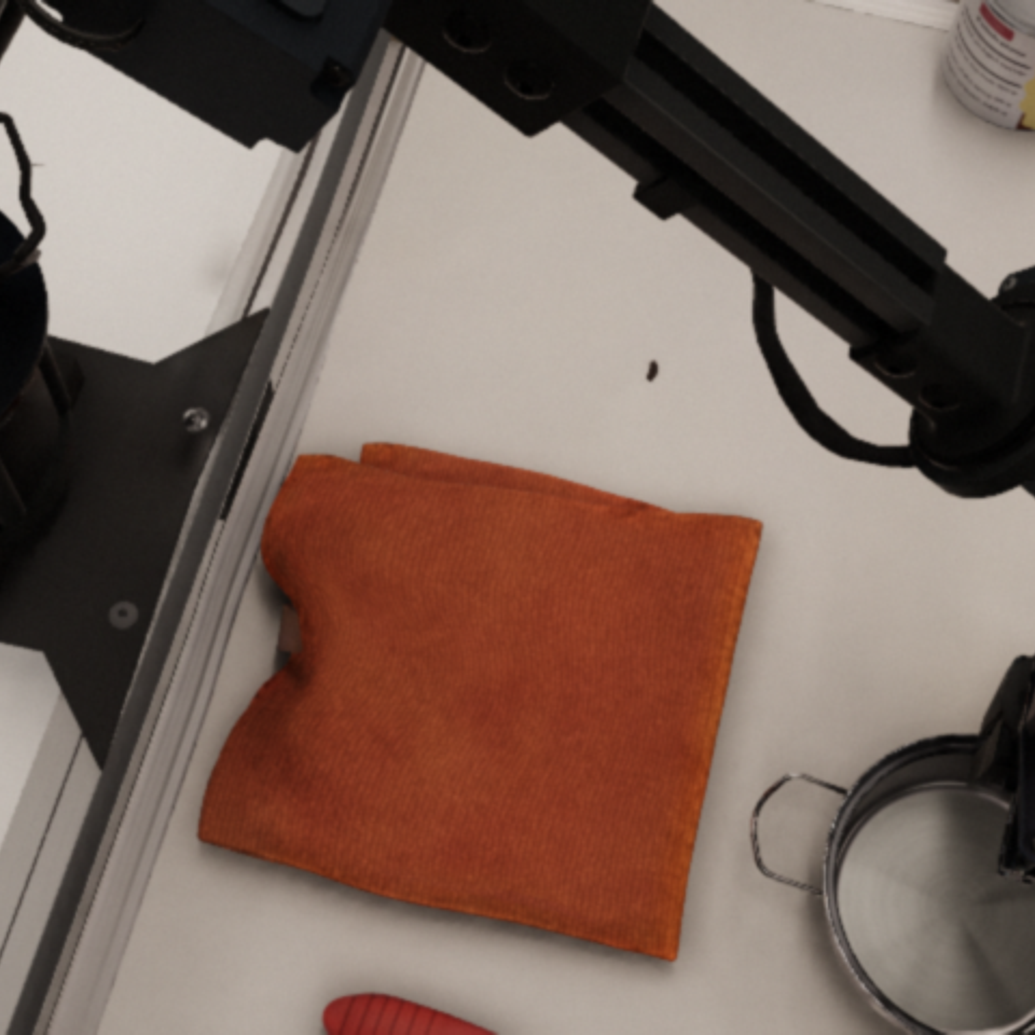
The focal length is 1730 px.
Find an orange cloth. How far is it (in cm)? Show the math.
Position in the image: (456, 658)
Endpoints: (276, 645), (715, 740)
Size in pixels = √((715 − 276)² + (740 − 645)²) = 449 px
Real size ≈ 14.7 cm
Distance from the camera = focal length × real size / size in pixels = 1730 × 14.7 / 449 = 56.6 cm
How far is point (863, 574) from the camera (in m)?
0.608
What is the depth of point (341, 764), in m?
0.551
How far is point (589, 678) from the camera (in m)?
0.574
